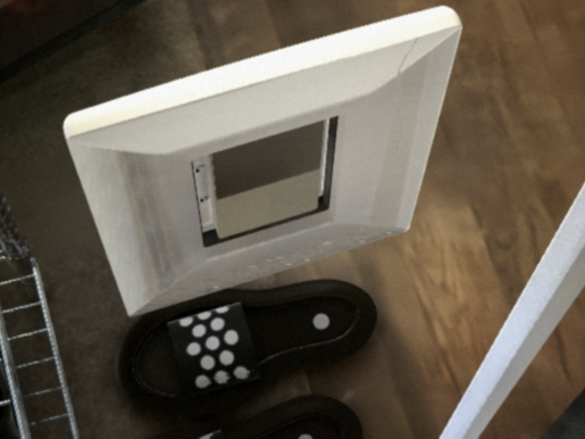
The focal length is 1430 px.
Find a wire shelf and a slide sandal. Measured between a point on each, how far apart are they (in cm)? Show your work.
Wire shelf: pixel (22, 258), depth ≈ 146.1 cm
Slide sandal: pixel (290, 322), depth ≈ 159.1 cm
Offset in the image plane ≈ 28.1 cm
Depth offset = 159.1 - 146.1 = 13.0 cm
Straight-line distance = sqrt(offset in the image plane^2 + depth offset^2) = sqrt(28.1^2 + 13.0^2) = 31.0 cm
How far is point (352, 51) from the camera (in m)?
0.276
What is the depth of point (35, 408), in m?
1.567
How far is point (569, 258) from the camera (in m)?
0.488
